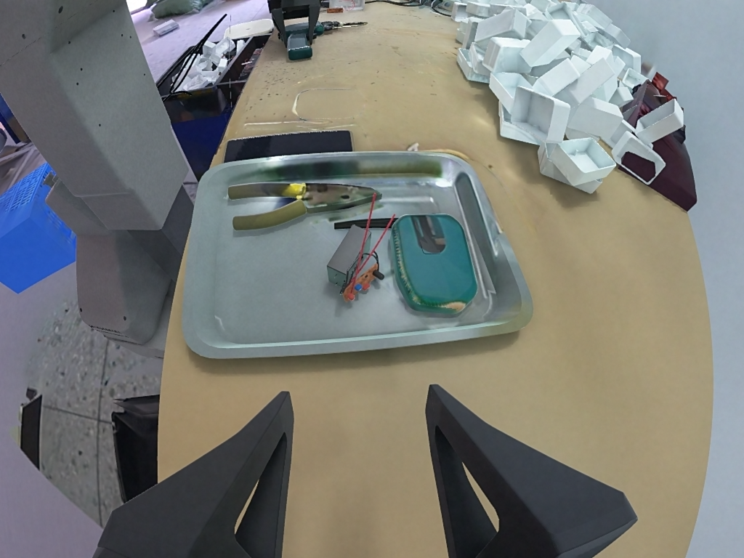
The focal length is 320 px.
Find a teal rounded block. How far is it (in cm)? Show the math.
Position in the image: (441, 275)
Edge pixels: (393, 269), (471, 258)
Size in pixels = √((471 - 393)² + (269 - 258)²) = 79 px
Real size ≈ 7.1 cm
Depth = focal length · real size / size in pixels = 320 · 7.1 / 79 = 28.8 cm
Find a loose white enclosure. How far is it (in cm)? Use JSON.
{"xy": [577, 160], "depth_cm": 35.2}
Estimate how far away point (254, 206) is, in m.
0.314
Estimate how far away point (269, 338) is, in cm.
25.4
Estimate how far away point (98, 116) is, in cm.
29.4
